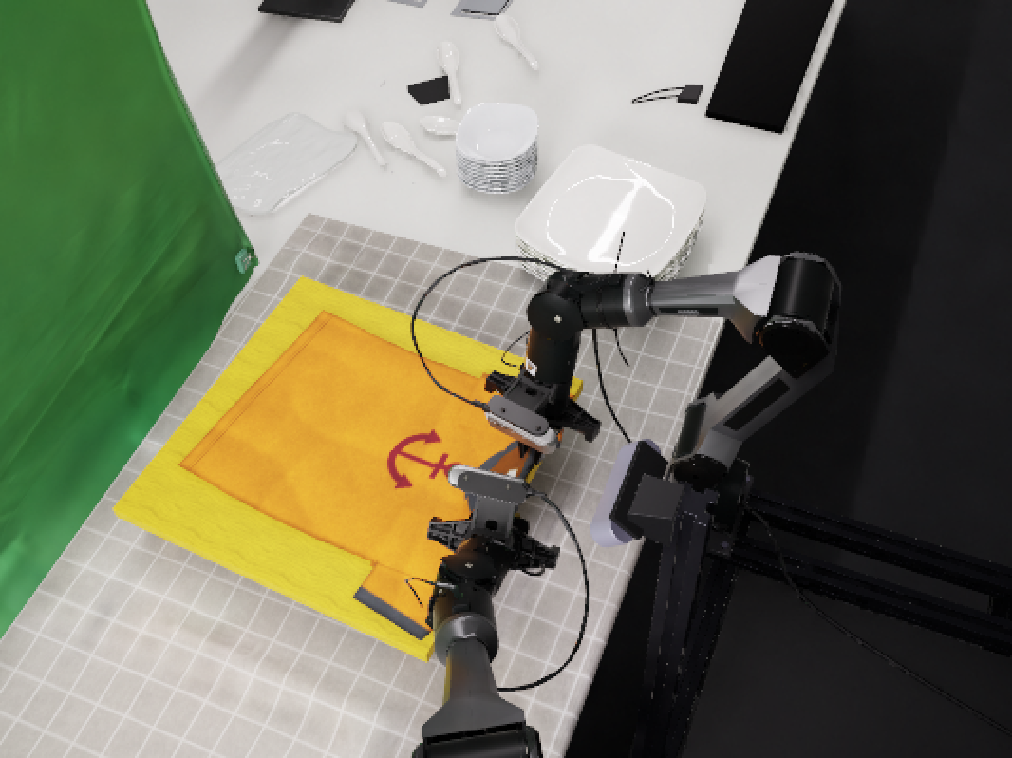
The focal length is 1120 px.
- closest to cam between the board at x=223, y=536 and the plastic bag at x=289, y=162?
a. the plastic bag
b. the board
- b. the board
- closest to cam between the plate at x=568, y=225 and the flat black panel at x=771, y=78?
a. the flat black panel
b. the plate
- b. the plate
- Width across the bowl at x=513, y=128, please.
a. 0.4 feet
b. 0.2 feet
- a. 0.4 feet
